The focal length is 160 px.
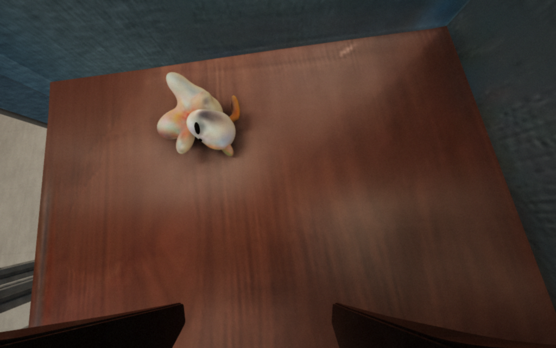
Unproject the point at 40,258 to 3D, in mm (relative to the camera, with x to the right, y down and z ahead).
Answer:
(-195, 70, 135)

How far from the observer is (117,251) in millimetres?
134

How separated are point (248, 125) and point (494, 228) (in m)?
0.219

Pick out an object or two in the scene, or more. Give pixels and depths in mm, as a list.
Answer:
- cream plush dog (181, 125): 130 mm

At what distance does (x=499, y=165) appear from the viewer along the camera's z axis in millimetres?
139

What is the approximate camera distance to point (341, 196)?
0.138 meters

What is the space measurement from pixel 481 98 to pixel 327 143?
0.467 feet

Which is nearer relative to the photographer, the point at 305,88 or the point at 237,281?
the point at 237,281

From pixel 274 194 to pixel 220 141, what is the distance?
0.199 ft

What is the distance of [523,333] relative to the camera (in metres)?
0.118

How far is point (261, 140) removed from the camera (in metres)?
0.147

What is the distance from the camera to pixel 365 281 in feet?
0.415

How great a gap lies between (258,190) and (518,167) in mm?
207

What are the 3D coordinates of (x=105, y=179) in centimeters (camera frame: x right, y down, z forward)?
(-15.3, 0.5, 14.5)

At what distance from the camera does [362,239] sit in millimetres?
132

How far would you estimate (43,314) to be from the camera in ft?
0.419
